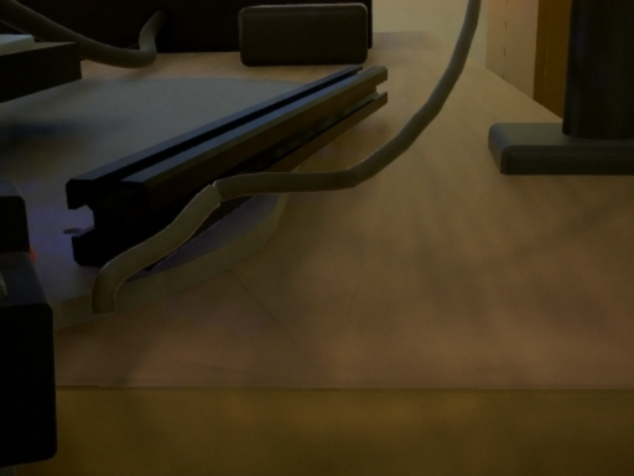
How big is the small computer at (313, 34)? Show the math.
True size ~ 11.4 cm
Endpoints: (239, 36), (367, 33)
Size in pixels = sqrt((367 - 239)**2 + (36 - 33)**2) = 128 px
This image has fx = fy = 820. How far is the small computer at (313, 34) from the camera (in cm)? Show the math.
Depth = focal length * true size / size in pixels = 820 * 11.4 / 128 = 73.0 cm
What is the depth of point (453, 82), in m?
0.24
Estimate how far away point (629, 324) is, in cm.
16.0
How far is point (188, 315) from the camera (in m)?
0.17
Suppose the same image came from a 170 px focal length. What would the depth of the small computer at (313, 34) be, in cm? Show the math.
Depth = focal length * true size / size in pixels = 170 * 11.4 / 128 = 15.1 cm
